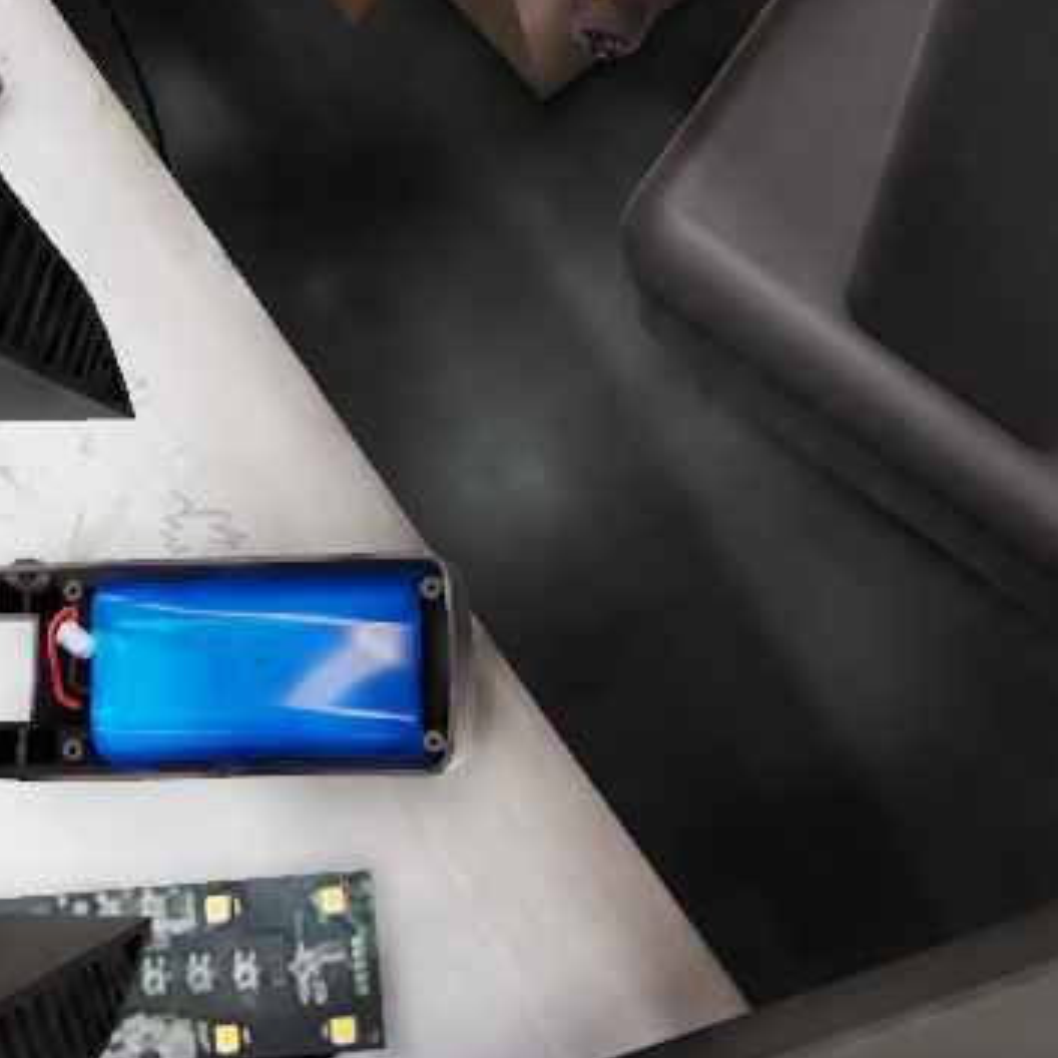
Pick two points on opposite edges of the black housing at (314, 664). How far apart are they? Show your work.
True size ≈ 9.0 cm
Edges: (33, 669), (474, 662)
Apparent size = √((474 − 33)² + (669 − 662)²) = 441 px
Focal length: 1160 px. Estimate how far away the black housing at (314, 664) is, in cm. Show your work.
Distance from the camera = focal length × true size / apparent size = 1160 × 9.0 / 441 = 23.7 cm
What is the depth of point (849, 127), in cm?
71.5
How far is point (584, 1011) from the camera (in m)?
0.254
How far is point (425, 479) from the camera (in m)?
0.997
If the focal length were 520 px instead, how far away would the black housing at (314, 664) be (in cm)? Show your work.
Distance from the camera = focal length × true size / apparent size = 520 × 9.0 / 441 = 10.6 cm
